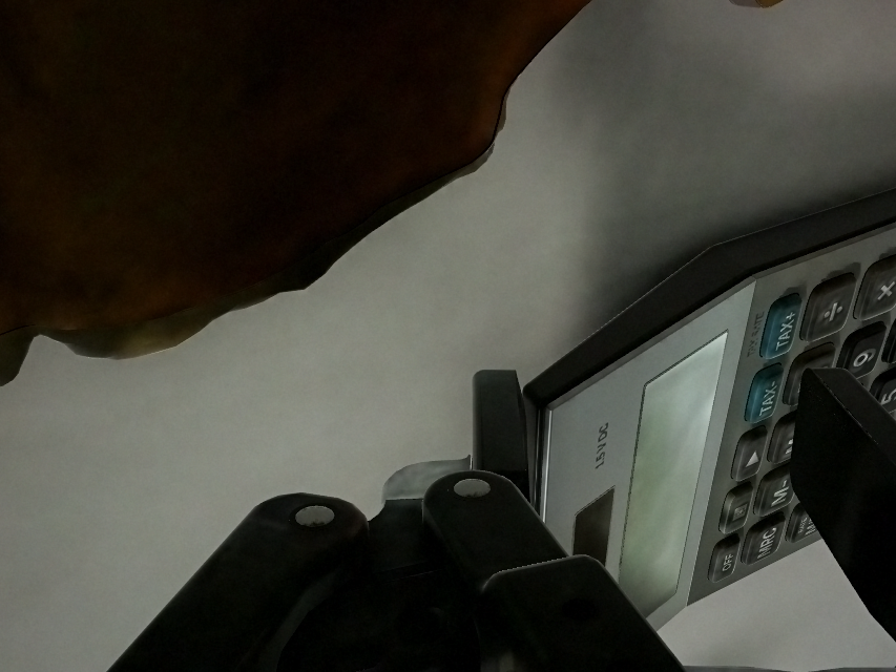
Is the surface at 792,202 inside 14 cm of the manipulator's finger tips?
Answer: Yep.
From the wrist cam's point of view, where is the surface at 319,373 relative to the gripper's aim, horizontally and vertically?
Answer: You point straight at the surface at 319,373 after moving 6 cm to the left and 0 cm up.
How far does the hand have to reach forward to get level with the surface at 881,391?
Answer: Only counting the approach direction, the surface at 881,391 is forward of the fingertip plane by 6 cm.
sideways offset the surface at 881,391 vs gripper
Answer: Centering the tool tip on the surface at 881,391 calls for a sideways translation of 6 cm to the right.
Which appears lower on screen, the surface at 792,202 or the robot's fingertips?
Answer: The robot's fingertips are lower in the shot.
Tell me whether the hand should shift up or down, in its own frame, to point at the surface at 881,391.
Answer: In the gripper frame, pointing straight at the surface at 881,391 requires the gripper to move down.
